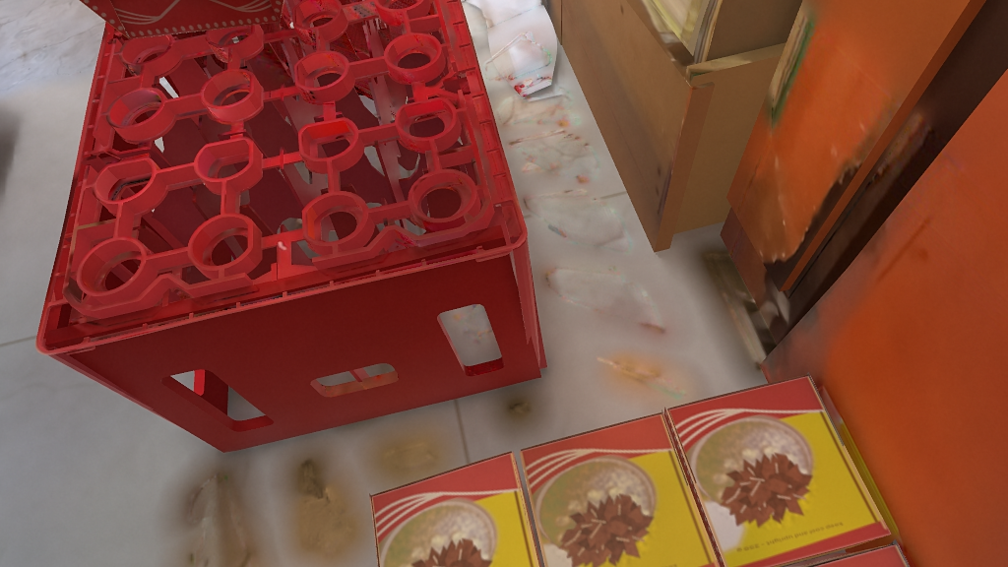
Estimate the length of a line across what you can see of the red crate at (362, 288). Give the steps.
Actual span ~ 28.2 cm
Edges: (56, 253), (513, 185)
Span in the image = sqrt((513 - 56)**2 + (253 - 185)**2) = 462 px
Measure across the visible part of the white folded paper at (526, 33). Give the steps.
Actual span ~ 8.3 cm
Edges: (490, 50), (552, 23)
Span in the image = sqrt((552 - 490)**2 + (50 - 23)**2) = 68 px
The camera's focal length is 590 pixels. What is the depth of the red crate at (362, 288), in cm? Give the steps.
Depth = focal length * actual span / span in the image = 590 * 28.2 / 462 = 36.0 cm
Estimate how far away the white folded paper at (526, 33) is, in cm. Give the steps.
Depth = focal length * actual span / span in the image = 590 * 8.3 / 68 = 72.0 cm
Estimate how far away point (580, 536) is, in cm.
37.8
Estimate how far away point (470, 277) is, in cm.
37.2
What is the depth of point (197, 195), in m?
0.402
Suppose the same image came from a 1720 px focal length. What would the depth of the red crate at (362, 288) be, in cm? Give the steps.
Depth = focal length * actual span / span in the image = 1720 * 28.2 / 462 = 105.0 cm
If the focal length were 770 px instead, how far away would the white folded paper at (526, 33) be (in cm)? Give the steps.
Depth = focal length * actual span / span in the image = 770 * 8.3 / 68 = 94.0 cm
